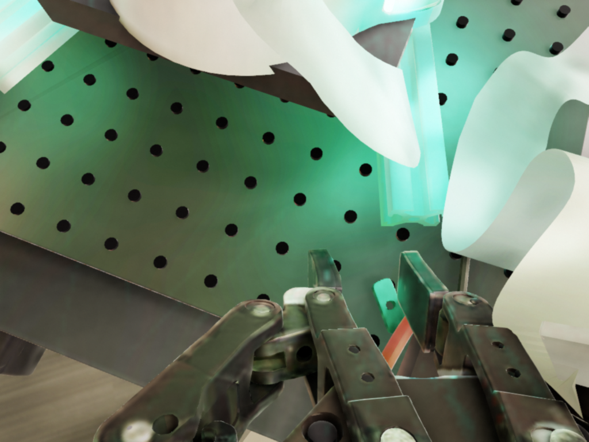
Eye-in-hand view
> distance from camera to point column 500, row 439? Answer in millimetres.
77 mm
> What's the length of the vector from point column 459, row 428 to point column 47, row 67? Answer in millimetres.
249 mm
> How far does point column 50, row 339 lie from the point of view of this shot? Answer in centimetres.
20.1 cm
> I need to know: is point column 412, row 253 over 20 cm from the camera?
no
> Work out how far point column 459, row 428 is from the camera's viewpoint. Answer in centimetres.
8.3 cm
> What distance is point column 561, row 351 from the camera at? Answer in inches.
3.1 in
